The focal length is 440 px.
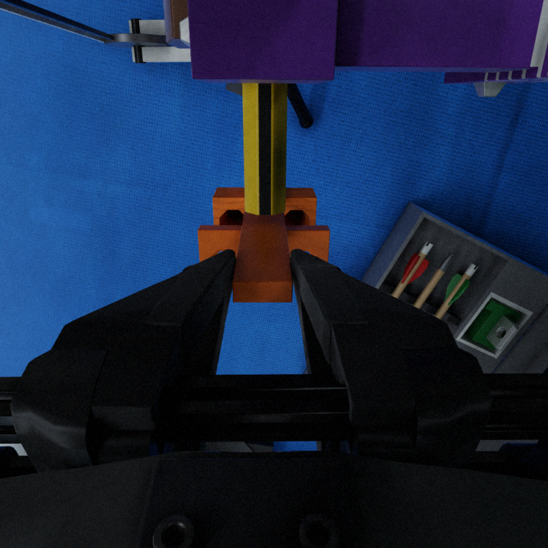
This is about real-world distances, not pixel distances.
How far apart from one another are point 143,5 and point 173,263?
0.790 ft

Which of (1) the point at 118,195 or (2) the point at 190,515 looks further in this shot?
(1) the point at 118,195

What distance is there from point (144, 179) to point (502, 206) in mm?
369

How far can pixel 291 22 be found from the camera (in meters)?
0.09

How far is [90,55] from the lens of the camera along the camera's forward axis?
395 mm

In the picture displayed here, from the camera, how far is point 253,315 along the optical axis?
0.50 m

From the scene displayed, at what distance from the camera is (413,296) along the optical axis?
1.474ft

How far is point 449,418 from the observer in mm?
77

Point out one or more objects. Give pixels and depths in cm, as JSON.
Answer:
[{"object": "red arrow", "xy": [419, 263], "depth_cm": 43.3}, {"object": "green arrow", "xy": [456, 286], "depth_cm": 44.7}]

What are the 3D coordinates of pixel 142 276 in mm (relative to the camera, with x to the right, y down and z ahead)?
(-144, 3, 477)

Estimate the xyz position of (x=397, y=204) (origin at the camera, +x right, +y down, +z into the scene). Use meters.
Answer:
(0.128, -0.072, 0.451)

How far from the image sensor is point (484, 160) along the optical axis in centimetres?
43.6

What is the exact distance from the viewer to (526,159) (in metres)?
0.44

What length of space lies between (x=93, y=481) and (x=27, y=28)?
451 mm

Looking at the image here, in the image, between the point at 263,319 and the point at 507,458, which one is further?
the point at 263,319

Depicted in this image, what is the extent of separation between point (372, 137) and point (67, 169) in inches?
11.91

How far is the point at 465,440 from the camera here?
0.08 metres

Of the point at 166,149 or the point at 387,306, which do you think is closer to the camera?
the point at 387,306
